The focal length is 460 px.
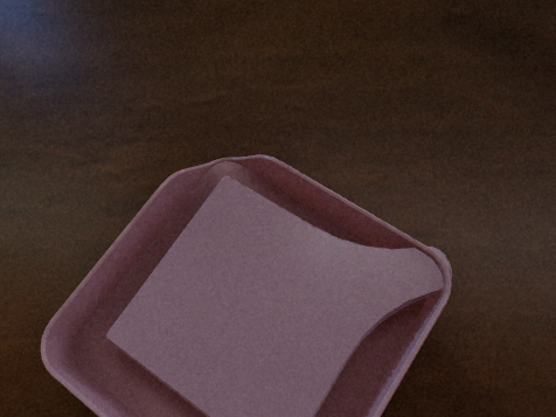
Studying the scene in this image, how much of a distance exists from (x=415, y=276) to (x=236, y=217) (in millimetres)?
37

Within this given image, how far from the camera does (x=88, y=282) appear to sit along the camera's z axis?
90mm

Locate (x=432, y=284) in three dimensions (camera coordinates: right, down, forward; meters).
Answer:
(0.029, 0.014, 0.087)

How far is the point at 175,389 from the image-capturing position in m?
0.08

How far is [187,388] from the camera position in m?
0.08

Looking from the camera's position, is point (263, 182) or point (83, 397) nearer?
point (83, 397)

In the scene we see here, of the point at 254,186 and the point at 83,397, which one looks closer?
the point at 83,397

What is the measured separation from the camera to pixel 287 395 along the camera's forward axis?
0.266 feet

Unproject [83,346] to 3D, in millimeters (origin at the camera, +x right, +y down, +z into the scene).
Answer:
(-42, 29, 95)

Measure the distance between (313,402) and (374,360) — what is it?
0.68 inches

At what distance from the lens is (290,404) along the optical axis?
8.1 centimetres

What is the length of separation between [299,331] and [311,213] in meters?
0.03

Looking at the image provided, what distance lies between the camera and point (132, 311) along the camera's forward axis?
8.8cm

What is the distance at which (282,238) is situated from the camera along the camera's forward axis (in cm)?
9.2

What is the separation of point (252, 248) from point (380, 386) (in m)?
0.04

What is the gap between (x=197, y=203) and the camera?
106mm

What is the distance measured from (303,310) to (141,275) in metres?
0.04

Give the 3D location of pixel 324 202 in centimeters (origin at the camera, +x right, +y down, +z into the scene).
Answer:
(1.0, -0.1, 9.8)

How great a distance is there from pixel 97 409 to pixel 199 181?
5.3cm

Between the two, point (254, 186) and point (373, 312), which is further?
point (254, 186)

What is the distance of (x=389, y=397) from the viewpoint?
79 millimetres
